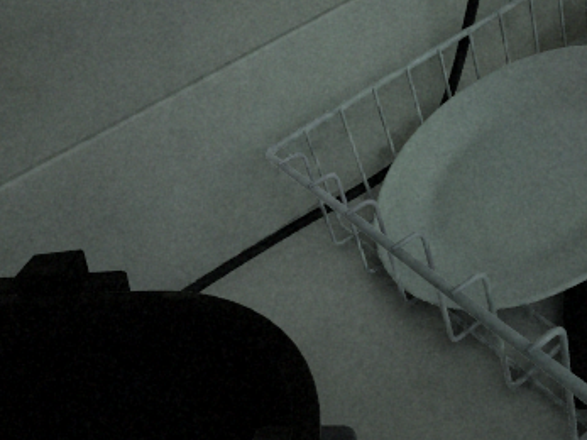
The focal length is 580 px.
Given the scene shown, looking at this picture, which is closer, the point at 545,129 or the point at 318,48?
the point at 545,129

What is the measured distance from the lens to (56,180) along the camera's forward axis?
0.412m

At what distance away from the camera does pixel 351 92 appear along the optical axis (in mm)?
490

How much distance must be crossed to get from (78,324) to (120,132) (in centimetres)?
31.0

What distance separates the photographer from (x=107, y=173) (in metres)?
0.426

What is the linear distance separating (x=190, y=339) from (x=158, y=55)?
332 millimetres

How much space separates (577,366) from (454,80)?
27.6 cm

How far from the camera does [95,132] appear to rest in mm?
417

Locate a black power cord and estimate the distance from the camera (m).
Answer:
(471, 11), 0.465 m

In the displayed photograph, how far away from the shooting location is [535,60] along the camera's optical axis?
43.3 cm

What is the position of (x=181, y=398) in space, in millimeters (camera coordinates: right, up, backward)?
(-25, -39, -133)

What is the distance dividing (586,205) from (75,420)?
0.315 m

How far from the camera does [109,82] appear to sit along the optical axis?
1.339ft

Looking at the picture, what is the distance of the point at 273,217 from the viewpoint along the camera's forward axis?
20.02 inches

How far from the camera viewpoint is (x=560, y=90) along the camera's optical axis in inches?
16.22

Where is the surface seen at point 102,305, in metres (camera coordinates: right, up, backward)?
(-0.040, -0.018, -0.126)
